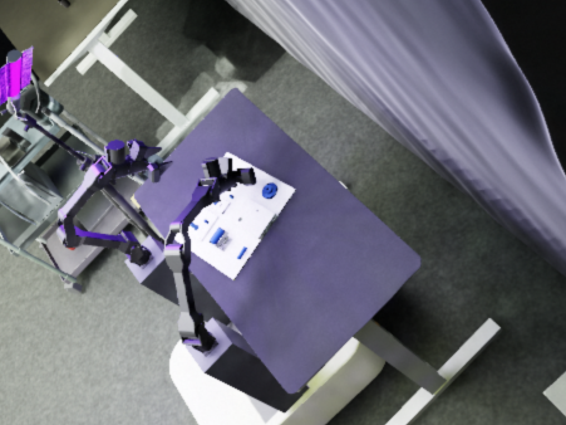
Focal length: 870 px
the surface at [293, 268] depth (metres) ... 2.91
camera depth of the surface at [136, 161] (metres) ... 2.95
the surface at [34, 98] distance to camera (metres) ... 3.88
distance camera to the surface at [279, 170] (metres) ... 3.13
